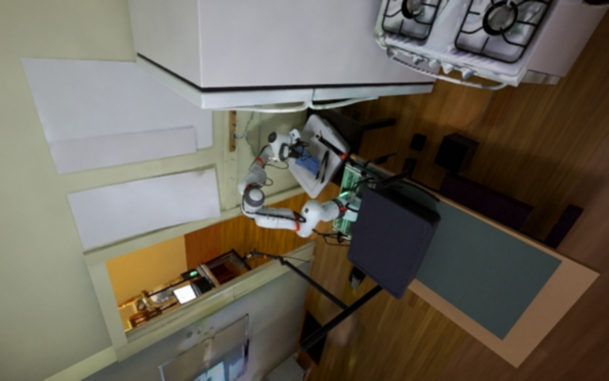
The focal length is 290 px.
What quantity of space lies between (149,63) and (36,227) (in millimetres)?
1047

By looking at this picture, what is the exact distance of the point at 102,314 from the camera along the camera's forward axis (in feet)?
6.57

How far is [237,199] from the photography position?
2341 millimetres

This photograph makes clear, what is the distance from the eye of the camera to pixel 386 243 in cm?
152.4

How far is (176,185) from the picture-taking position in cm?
188.3

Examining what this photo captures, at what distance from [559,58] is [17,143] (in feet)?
7.80

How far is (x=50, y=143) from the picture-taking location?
137.7 cm

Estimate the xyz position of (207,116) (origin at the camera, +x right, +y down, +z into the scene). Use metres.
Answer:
(-0.609, -0.465, 1.826)

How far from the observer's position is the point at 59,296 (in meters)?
1.74

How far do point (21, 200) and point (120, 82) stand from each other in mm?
737

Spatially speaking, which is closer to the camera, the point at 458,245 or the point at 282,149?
the point at 458,245

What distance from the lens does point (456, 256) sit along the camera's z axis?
1436mm

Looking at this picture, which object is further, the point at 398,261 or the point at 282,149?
the point at 282,149

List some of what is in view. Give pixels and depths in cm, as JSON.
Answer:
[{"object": "fridge door", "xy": [342, 91], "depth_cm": 142.7}, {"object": "white paper sheet", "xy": [77, 85], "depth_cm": 134.4}, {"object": "stove", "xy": [465, 18], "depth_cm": 102.2}, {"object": "white plastic bin", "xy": [334, 162], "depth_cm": 211.2}, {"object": "freezer door", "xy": [206, 100], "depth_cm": 99.0}, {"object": "large paper sheet", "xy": [142, 212], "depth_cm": 183.5}]

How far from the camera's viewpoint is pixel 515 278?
126.0 centimetres

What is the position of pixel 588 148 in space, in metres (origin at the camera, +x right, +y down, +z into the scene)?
(1.499, -0.220, 1.536)

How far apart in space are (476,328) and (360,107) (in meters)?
1.81
